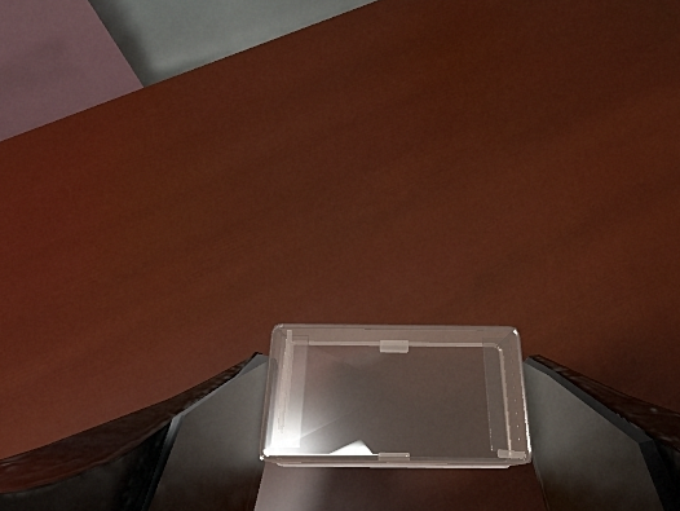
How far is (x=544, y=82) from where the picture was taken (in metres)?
0.225

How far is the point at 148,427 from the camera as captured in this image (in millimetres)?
74

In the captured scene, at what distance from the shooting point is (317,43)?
0.833 feet

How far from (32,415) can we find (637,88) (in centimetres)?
28.3

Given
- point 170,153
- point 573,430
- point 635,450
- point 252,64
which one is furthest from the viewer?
point 252,64

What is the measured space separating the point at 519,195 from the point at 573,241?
0.029 metres

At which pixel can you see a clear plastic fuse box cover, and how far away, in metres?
(322, 379), 0.116 metres

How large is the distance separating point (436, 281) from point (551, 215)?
57mm

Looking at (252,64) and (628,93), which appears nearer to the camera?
(628,93)

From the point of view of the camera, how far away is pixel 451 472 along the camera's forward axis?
154 mm

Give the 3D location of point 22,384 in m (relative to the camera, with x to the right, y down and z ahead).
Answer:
(-0.111, 0.045, 0.186)

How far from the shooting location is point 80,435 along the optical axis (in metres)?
0.072

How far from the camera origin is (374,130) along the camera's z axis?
22.3 centimetres

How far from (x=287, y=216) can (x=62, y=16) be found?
0.123m

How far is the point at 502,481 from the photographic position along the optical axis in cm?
15.1

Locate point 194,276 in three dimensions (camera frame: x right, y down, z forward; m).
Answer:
(-0.056, 0.008, 0.198)

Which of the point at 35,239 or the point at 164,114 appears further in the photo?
the point at 164,114

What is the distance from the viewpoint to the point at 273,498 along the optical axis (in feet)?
0.517
